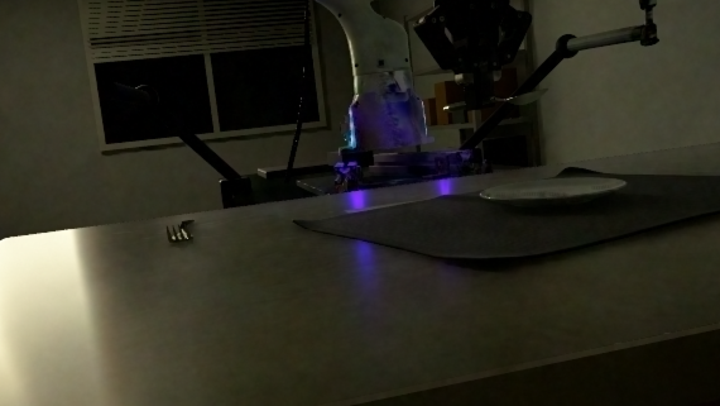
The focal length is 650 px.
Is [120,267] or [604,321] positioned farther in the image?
[120,267]

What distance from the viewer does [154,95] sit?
4.367 ft

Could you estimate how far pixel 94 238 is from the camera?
789mm

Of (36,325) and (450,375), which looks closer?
(450,375)

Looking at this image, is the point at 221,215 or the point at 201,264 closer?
the point at 201,264

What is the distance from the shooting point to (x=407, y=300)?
37.3 cm

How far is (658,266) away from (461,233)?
0.181 meters

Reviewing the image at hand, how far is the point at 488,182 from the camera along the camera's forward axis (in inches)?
36.54

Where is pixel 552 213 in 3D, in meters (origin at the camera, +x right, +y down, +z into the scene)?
(0.176, 0.009, 0.596)

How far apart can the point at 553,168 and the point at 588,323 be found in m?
0.753

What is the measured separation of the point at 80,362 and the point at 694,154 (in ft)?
3.128

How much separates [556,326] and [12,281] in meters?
0.475

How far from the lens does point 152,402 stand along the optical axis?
0.263 metres

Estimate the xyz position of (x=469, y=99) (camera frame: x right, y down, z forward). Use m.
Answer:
(0.114, -0.108, 0.675)

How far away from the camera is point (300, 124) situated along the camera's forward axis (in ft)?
4.267

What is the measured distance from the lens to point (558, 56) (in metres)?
1.512

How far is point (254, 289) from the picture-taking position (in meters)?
0.440

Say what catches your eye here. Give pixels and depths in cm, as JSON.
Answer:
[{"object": "dark placemat", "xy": [620, 216], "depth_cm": 54.2}, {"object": "white plate", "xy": [551, 199], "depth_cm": 59.0}]
